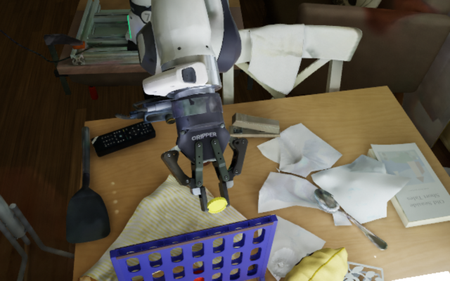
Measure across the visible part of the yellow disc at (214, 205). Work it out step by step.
Physical span ≈ 3.1 cm
Edge pixels: (207, 207), (227, 202)
Span in pixels = √((227 - 207)² + (207 - 202)²) = 21 px
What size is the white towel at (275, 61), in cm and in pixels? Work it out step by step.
Physical span ≈ 19.0 cm
Edge pixels: (274, 89), (277, 23)
Span in pixels = √((277 - 274)² + (89 - 23)²) = 66 px
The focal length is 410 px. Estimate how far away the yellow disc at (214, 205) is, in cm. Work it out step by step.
Distance from the camera = focal length × physical span / span in pixels = 410 × 3.1 / 21 = 60.5 cm
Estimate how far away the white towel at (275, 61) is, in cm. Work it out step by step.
Distance from the camera = focal length × physical span / span in pixels = 410 × 19.0 / 66 = 118.0 cm
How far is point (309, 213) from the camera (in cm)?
94.2
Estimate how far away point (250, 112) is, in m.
1.17
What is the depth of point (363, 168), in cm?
99.1
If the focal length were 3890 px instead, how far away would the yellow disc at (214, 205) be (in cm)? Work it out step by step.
Distance from the camera = focal length × physical span / span in pixels = 3890 × 3.1 / 21 = 574.2 cm
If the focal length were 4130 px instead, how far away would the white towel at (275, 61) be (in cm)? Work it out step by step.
Distance from the camera = focal length × physical span / span in pixels = 4130 × 19.0 / 66 = 1188.9 cm
